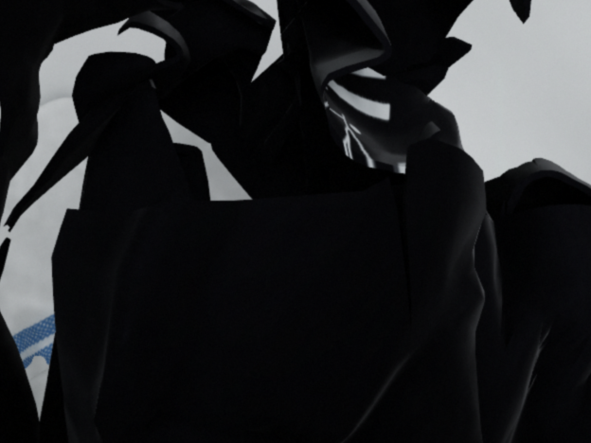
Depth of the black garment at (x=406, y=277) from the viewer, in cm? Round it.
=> 13 cm.
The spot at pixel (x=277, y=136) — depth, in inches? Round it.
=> 12 in.
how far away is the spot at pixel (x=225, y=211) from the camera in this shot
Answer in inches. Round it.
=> 4 in.
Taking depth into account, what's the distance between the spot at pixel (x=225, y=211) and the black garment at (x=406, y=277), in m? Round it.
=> 0.04 m.
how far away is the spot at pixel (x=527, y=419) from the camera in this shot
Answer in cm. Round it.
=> 20 cm.
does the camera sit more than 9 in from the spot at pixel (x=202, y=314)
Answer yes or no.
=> No.
